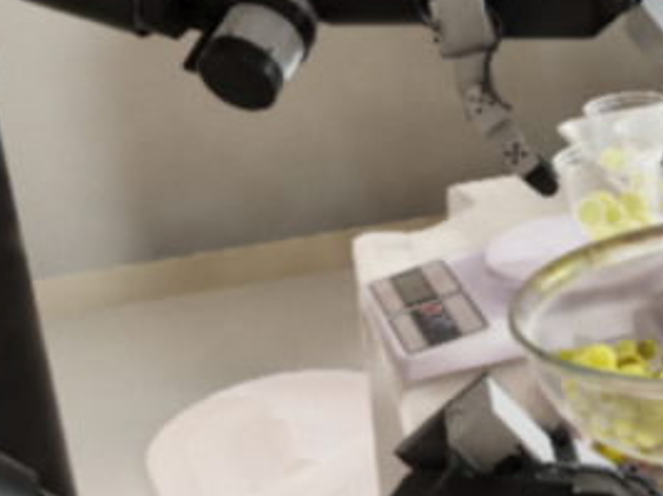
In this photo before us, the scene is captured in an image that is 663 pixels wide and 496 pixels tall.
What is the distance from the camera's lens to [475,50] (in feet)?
3.80

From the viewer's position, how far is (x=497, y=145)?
1164mm

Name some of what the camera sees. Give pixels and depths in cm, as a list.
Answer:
- clear bowl (569,298): 106.2 cm

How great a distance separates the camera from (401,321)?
1.20 metres

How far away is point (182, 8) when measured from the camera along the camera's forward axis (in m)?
1.32

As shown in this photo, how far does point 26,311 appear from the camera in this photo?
1.16 m

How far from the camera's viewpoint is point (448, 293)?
3.989 feet

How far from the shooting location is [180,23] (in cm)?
133.0

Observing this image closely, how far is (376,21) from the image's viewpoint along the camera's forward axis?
4.140ft
